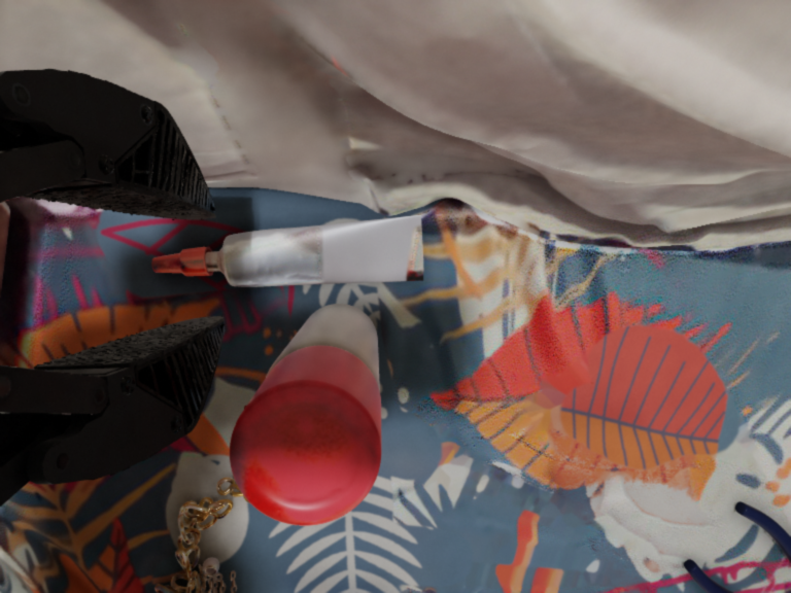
Estimate how far the glue tube at pixel 320,264 sits to the left or right of the gripper tips. 2.9 cm right
Could you work out how far sideways the hand needs to shift to line up with the pliers at pixel 779,532? 25.7 cm right
Straight-line distance, gripper fingertips to the surface at 332,284? about 7.3 cm
In the left-right direction, how far is the surface at 537,383 from the fingers? 13.2 cm right
How far must the end effector move forward until its tips are level with the pliers at pixel 779,532? about 9.6 cm
Report the distance the glue tube at pixel 320,264 lies ahead of the fingertips along the gripper's heading. about 5.1 cm
